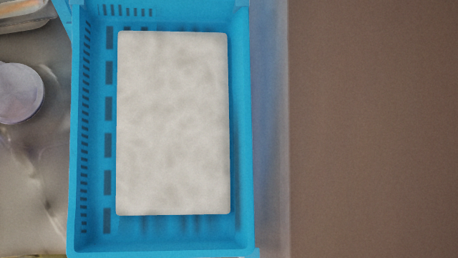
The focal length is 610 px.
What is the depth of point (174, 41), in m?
0.70
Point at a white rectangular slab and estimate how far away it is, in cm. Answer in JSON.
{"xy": [167, 153], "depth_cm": 67.3}
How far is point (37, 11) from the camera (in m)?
0.90
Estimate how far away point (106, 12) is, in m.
0.70
